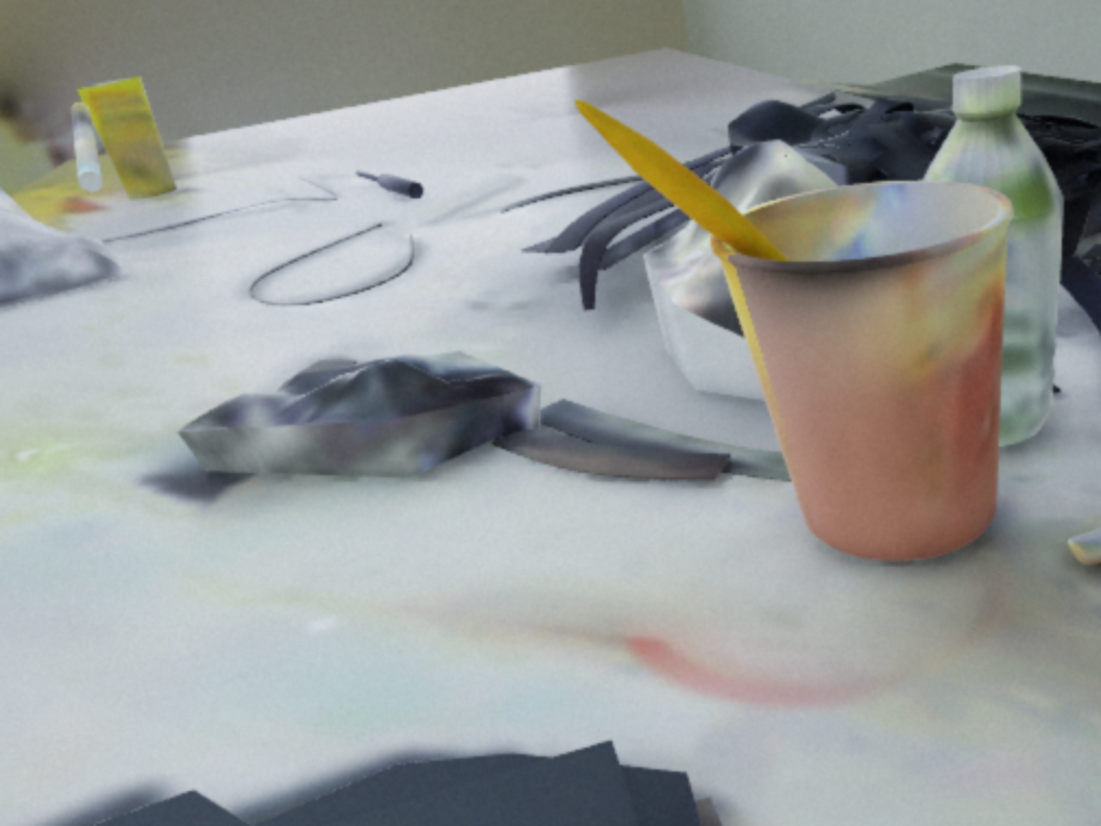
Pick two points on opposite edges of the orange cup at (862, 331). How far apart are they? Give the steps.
Physical span: about 16.4 cm
Edges: (862, 183), (862, 557)
Apparent span = 557 - 183 = 374 px
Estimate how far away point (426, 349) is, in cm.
76.0
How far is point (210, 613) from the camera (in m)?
0.47
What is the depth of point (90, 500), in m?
0.61
